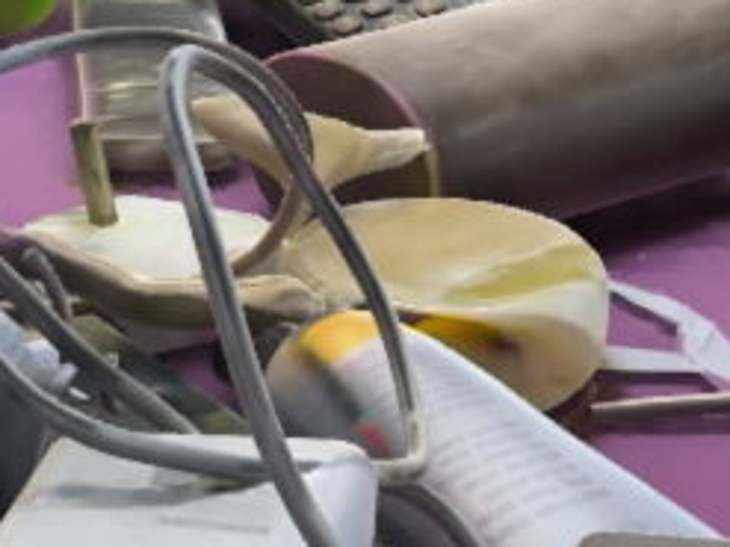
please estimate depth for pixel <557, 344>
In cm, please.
44.1 cm
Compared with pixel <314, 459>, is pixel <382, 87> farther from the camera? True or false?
true
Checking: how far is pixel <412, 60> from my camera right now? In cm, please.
50.6 cm
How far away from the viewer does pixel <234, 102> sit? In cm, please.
46.6 cm
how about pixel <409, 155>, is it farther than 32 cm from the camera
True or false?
true
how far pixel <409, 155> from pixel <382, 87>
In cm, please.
2.0 cm
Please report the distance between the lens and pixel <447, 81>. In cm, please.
50.2 cm
